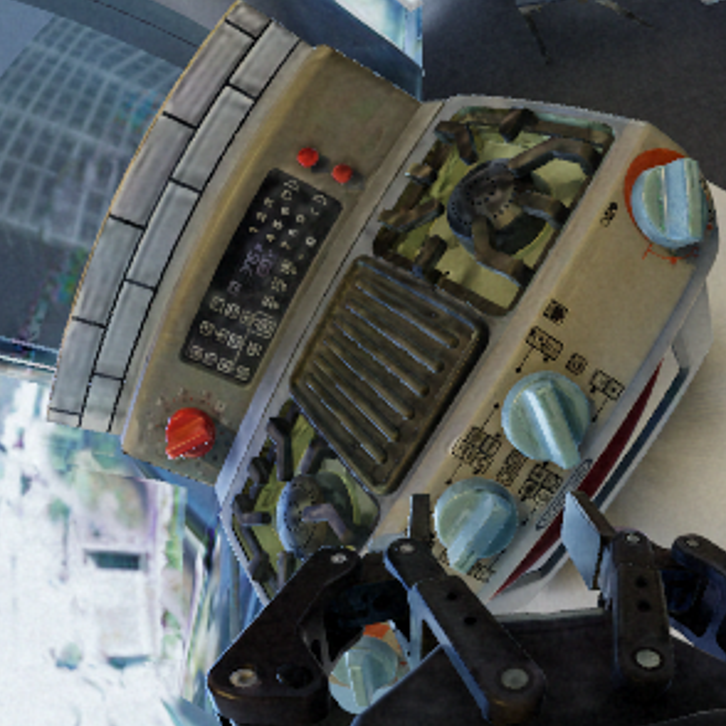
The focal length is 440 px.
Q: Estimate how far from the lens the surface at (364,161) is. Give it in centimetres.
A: 30.6 centimetres, roughly.
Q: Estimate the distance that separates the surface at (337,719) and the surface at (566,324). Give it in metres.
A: Roughly 0.177 metres.
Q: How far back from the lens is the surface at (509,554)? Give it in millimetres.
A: About 203 millimetres from the camera.
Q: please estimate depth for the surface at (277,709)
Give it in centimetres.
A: The depth is 6.0 centimetres.
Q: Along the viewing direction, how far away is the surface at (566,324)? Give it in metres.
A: Depth: 0.184 metres.
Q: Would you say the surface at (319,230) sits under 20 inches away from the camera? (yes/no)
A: yes
